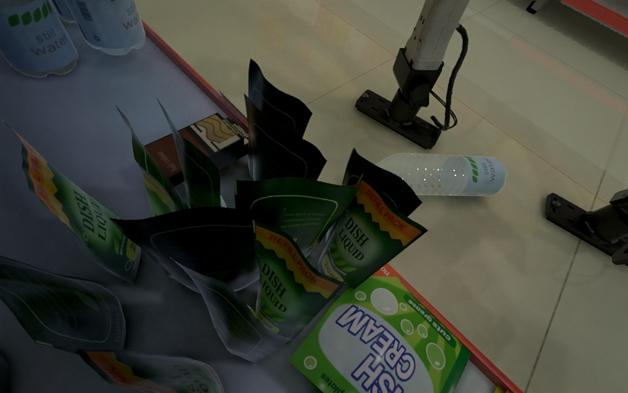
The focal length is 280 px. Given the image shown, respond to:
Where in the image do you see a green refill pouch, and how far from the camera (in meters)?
(274, 250), 0.187 meters

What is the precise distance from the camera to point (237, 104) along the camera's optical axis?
57.9cm

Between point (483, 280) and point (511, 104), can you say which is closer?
point (483, 280)

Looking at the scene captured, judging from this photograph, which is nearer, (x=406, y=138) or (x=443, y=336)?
(x=443, y=336)

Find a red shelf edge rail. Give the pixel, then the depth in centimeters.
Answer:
(496, 376), 28.0 centimeters

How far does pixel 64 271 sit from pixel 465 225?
0.59 metres

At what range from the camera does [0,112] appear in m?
0.34

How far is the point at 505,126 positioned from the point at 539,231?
11.99 inches

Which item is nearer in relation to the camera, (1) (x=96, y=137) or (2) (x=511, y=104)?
(1) (x=96, y=137)

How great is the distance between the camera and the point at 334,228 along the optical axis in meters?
0.27

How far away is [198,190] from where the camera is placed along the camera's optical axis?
233 mm

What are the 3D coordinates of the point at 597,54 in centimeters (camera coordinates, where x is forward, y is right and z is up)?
(109.8, 112.0, 55.8)

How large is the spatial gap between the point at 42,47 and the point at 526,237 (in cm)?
82.6

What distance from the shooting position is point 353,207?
9.06 inches

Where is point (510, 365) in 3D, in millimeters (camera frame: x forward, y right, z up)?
(409, 289, -248)

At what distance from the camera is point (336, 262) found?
0.27m

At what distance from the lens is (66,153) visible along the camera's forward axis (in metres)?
0.33

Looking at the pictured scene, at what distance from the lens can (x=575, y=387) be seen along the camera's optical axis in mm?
411

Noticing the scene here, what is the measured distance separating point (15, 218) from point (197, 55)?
49.3 cm
